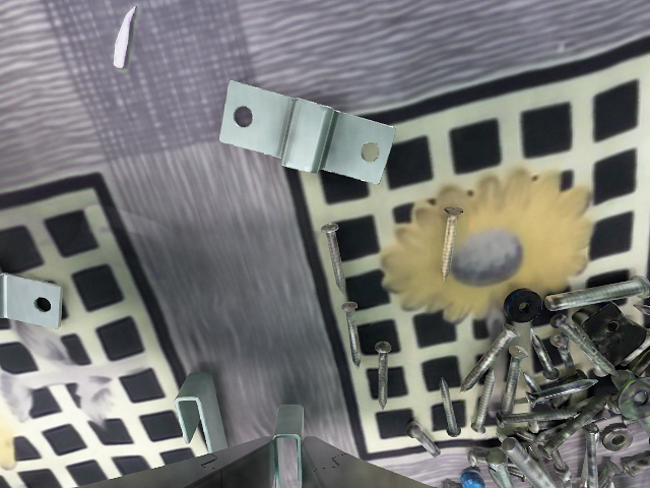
**Question:** Quick sanity check: the wide grey washer at (640, 383) more than 2 in out from the camera?
**Answer:** yes

**Question:** For this image, determine the depth of the bent metal hook at (295, 421).
**Answer:** about 4.6 in

**Question:** Is the small dark washer at (528, 309) further back in the scene than the small silver bracket at (301, 148)?
**Answer:** yes

